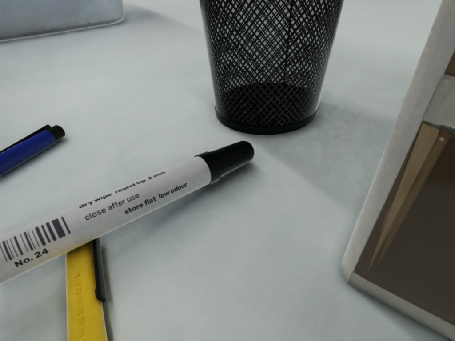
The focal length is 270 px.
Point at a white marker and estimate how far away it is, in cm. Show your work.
Pixel: (139, 198)
Opposite edges: (91, 198), (107, 232)
Size in pixels = sqrt((107 - 91)**2 + (232 - 198)**2) = 38 px
Actual size ~ 1.5 cm
Depth = focal length * actual size / size in pixels = 270 * 1.5 / 38 = 10.7 cm
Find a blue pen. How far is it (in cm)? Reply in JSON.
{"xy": [6, 155], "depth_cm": 16.2}
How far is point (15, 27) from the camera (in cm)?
45.2
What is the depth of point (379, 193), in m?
0.072
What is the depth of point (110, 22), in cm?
51.9
